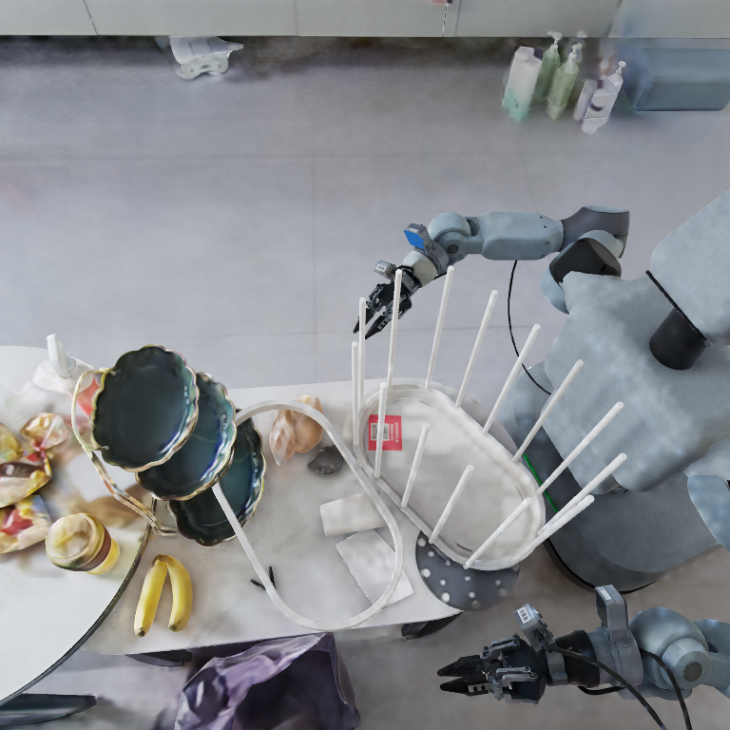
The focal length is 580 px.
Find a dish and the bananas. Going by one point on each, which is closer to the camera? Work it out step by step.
Dish: at (158, 404), depth ≈ 87.1 cm
Bananas: at (182, 573), depth ≈ 102.7 cm
Compare the depths: 87.1 < 102.7
Answer: dish
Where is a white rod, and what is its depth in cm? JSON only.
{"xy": [566, 517], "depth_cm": 80.6}
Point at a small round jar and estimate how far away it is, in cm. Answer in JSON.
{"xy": [88, 556], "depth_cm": 91.8}
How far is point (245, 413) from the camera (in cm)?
112.3
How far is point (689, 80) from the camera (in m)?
2.31
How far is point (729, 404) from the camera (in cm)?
83.9
